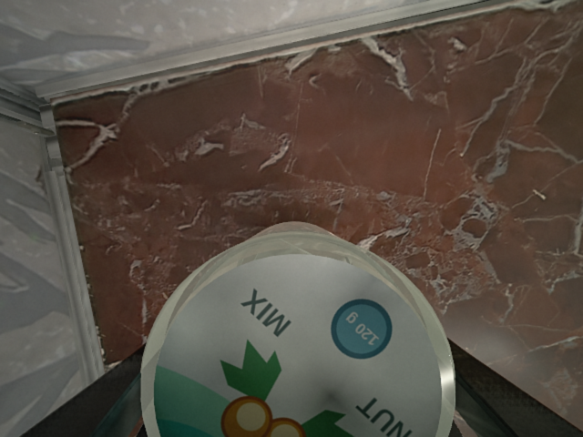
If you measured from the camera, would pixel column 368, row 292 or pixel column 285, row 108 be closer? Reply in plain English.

Looks like pixel column 368, row 292.

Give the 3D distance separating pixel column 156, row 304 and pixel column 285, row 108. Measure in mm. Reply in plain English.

I'd say 204 mm.

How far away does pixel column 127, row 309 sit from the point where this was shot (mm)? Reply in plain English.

Roughly 186 mm.

